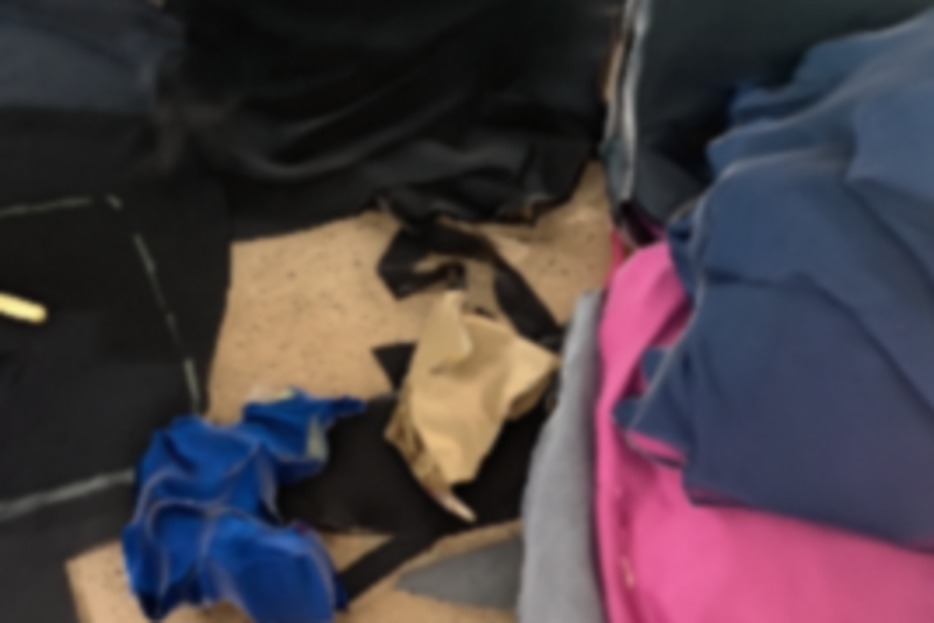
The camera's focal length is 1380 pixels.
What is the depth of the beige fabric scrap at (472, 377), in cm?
84.2
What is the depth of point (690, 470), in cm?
68.8
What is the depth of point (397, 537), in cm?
78.9
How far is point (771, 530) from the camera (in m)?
0.668
